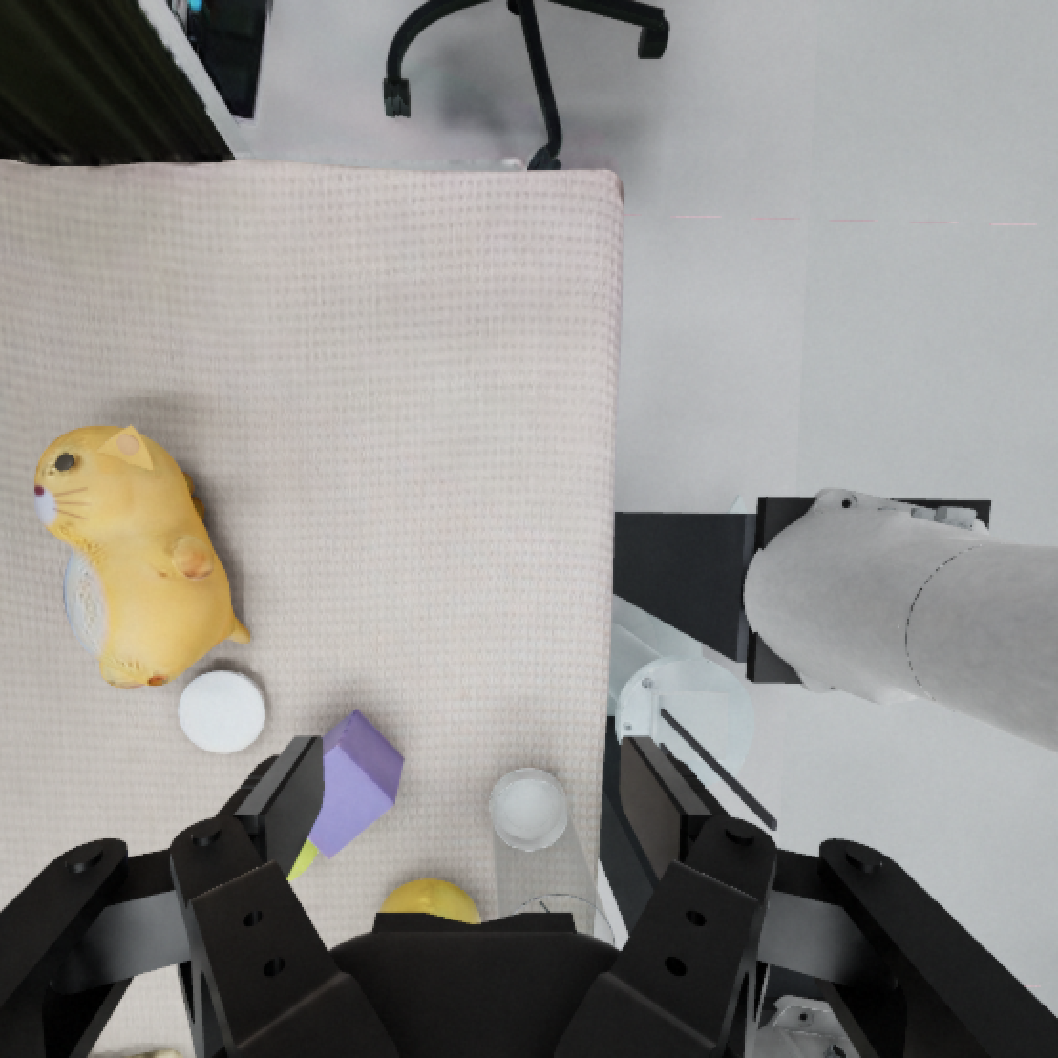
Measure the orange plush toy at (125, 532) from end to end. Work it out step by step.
Physical size ≈ 19.4 cm
Edge pixels: (87, 426), (177, 677)
Size in the image = √((177 - 87)² + (677 - 426)²) = 267 px
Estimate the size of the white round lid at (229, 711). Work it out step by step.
Physical size ≈ 7.8 cm
Edge pixels: (178, 711), (265, 711)
Size in the image = 265 - 178 = 87 px
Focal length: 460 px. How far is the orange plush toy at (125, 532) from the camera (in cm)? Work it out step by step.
Depth = focal length × physical size / size in the image = 460 × 19.4 / 267 = 33.4 cm
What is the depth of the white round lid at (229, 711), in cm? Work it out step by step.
Depth = focal length × physical size / size in the image = 460 × 7.8 / 87 = 41.2 cm
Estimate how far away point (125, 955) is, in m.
0.080
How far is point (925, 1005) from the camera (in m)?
0.061
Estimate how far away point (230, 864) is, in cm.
8.1
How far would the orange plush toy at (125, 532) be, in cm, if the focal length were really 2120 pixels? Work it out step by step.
Depth = focal length × physical size / size in the image = 2120 × 19.4 / 267 = 154.0 cm
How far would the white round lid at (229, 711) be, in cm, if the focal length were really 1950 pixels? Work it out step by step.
Depth = focal length × physical size / size in the image = 1950 × 7.8 / 87 = 174.8 cm
